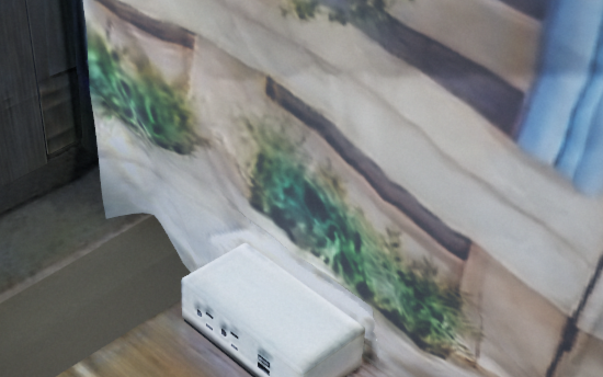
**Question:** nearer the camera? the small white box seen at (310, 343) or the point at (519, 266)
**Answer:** The point at (519, 266)

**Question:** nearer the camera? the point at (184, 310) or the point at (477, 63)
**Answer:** The point at (477, 63)

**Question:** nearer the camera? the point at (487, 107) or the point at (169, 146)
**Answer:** The point at (487, 107)

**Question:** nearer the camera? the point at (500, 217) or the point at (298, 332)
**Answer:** The point at (500, 217)

